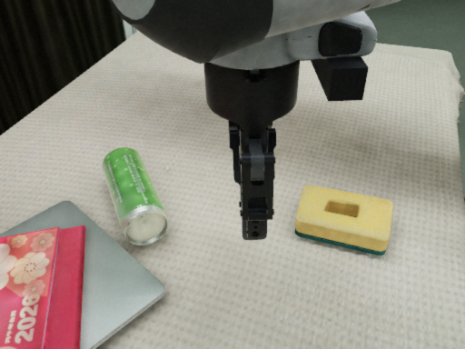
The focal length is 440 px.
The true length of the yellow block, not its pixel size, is 10.8 cm.
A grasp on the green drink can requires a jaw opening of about 5.4 cm.
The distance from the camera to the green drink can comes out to 49.6 cm.
